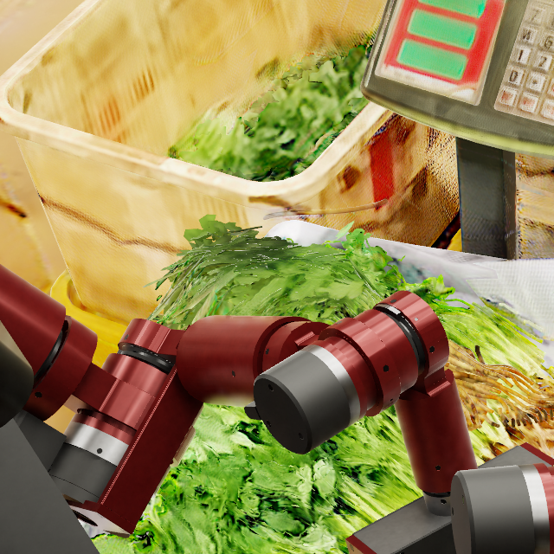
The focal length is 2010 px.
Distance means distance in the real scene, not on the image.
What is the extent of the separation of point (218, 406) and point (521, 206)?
1.973 ft

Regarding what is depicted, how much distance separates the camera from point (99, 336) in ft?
8.78

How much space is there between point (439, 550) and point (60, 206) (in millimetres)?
1320

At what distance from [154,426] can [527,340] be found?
0.60 metres

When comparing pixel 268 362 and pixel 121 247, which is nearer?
pixel 268 362

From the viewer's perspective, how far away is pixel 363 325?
4.141 ft

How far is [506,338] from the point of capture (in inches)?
75.98

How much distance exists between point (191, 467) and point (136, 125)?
110.2 centimetres

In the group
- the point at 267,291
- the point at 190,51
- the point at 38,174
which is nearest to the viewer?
the point at 267,291

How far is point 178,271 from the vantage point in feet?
6.02

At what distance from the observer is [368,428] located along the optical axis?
5.928 ft

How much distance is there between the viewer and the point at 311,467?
5.646 ft

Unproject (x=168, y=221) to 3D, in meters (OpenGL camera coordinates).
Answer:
(-0.133, 0.068, -2.453)

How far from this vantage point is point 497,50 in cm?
185.4

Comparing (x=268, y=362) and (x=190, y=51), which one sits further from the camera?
(x=190, y=51)

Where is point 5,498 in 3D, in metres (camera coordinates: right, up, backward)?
(-0.144, -0.118, -1.070)

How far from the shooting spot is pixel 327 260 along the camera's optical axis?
181.2 cm

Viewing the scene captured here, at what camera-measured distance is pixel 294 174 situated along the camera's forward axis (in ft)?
8.97

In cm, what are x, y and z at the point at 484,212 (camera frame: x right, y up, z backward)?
(20.5, 6.4, -198.7)

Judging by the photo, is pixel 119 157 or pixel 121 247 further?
pixel 121 247

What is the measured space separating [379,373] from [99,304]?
1466mm

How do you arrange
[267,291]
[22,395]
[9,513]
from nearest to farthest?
[22,395]
[9,513]
[267,291]
